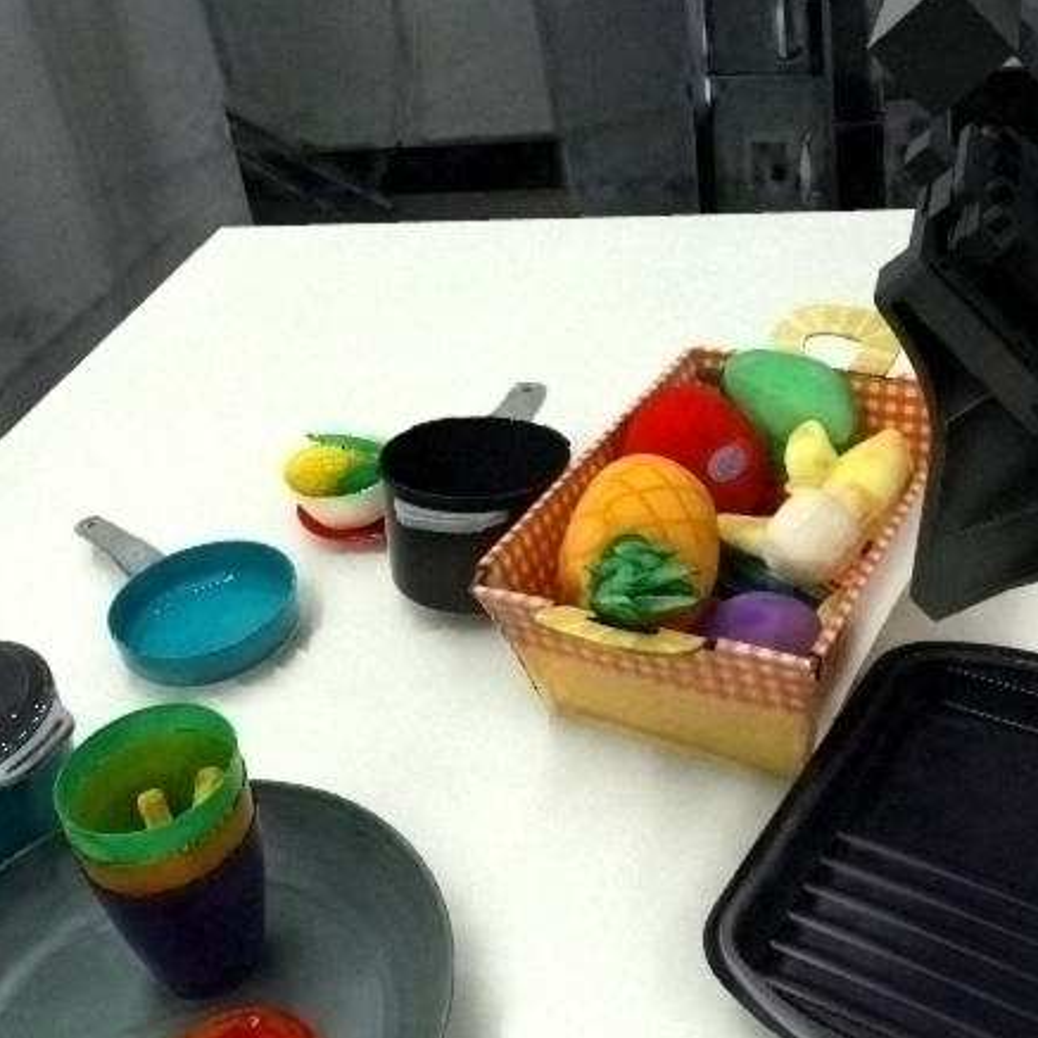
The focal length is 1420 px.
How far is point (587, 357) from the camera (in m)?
1.113
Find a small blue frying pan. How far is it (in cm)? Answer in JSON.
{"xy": [179, 635], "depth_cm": 86.4}
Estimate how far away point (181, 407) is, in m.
1.134
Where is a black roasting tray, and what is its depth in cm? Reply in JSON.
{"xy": [899, 946], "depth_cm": 60.1}
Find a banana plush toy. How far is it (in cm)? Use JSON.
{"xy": [844, 516], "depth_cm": 72.8}
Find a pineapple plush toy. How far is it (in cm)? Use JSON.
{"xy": [652, 502], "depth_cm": 70.2}
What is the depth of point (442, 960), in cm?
59.6
